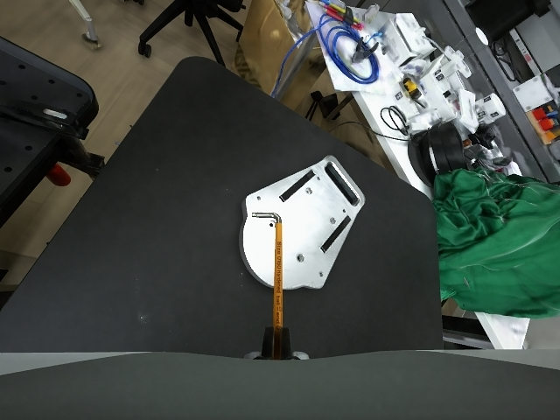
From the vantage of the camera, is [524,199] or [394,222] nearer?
[394,222]

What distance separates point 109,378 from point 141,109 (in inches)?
53.51

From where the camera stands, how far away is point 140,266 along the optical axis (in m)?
0.274

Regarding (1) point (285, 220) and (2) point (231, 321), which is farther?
(1) point (285, 220)

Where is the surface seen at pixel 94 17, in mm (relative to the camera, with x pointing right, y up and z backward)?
(-929, 964, -1112)

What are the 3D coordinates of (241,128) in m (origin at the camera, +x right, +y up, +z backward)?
(-0.070, 0.147, -0.399)

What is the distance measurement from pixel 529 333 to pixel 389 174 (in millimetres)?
1614

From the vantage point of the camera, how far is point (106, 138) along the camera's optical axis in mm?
983

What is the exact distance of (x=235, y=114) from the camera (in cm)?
40.2

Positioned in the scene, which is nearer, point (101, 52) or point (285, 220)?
point (285, 220)

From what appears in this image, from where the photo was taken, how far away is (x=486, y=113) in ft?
2.877

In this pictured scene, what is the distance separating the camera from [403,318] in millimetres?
445

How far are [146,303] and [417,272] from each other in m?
0.530

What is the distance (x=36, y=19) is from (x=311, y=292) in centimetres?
163.5

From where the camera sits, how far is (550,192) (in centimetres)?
57.7

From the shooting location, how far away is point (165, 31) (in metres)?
1.273

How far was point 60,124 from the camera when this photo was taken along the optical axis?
0.246 metres

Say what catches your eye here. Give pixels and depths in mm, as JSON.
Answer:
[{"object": "white sheet", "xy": [350, 85], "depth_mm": 639}, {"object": "silver metal plate", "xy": [306, 223], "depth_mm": 379}, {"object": "black chair", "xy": [204, 10], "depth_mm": 1057}, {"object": "light grey chair", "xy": [80, 8], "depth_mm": 931}]
